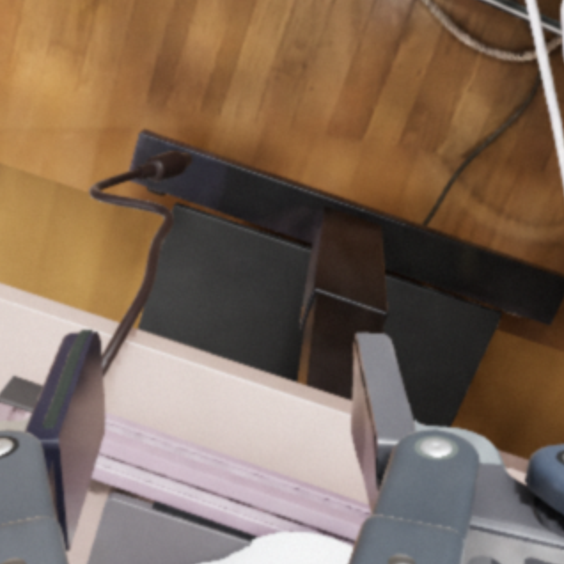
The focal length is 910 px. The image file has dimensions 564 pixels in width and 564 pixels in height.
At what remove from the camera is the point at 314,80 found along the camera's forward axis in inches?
51.36

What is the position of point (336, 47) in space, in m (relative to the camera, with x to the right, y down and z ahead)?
(0.076, -0.333, 1.286)

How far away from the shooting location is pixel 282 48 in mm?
1292

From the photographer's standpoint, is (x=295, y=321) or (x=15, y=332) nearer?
(x=15, y=332)

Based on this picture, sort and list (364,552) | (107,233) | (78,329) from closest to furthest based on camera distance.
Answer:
(364,552)
(78,329)
(107,233)

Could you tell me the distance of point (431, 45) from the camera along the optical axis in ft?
4.184

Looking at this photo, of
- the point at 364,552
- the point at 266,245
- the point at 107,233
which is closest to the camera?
the point at 364,552

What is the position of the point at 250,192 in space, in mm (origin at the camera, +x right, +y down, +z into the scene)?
(-43, -124, 1250)

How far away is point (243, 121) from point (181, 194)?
0.159 m

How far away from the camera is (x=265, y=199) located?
1.252 metres

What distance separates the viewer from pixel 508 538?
0.400 feet

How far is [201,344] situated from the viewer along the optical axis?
131.8 cm

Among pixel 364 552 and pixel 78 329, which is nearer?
pixel 364 552

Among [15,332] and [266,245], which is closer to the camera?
[15,332]

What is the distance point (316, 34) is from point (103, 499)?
792mm

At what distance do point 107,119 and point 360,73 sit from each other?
0.381 m

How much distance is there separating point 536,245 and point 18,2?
83.8 centimetres

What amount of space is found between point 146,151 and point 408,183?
0.390m

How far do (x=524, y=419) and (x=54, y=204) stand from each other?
0.818m

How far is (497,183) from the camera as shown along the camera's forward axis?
4.386ft

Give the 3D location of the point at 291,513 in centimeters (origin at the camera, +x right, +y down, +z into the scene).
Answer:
(0.7, 16.9, 66.4)

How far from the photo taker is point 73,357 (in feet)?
0.509

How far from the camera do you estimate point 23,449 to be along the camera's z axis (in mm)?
125
